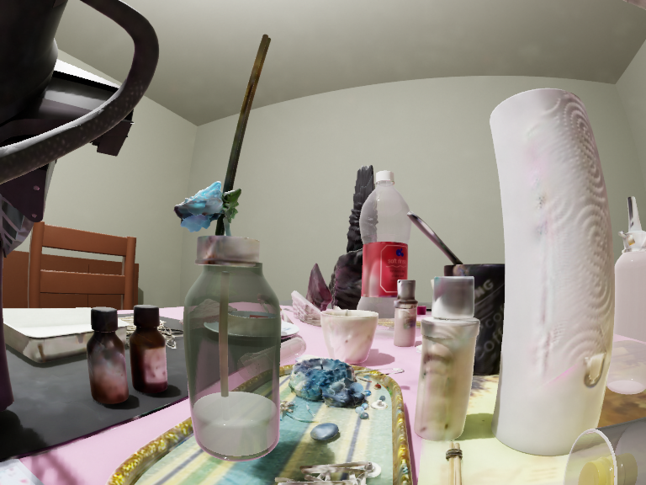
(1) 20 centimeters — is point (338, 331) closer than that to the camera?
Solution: No
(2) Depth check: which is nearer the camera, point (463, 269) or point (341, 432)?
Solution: Point (341, 432)
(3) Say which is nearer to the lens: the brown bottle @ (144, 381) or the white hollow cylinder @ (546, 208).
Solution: The white hollow cylinder
